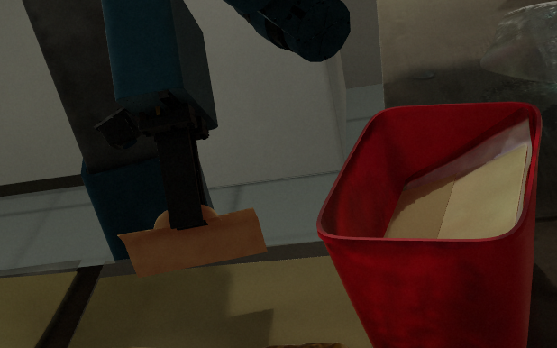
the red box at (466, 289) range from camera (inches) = 15.6
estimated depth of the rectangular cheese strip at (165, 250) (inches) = 21.3
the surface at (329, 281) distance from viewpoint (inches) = 21.8
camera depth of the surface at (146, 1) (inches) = 18.7
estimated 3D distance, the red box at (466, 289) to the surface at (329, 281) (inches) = 6.8
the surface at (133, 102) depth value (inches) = 19.0
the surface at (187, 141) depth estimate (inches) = 20.4
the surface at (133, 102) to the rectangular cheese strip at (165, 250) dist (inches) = 4.8
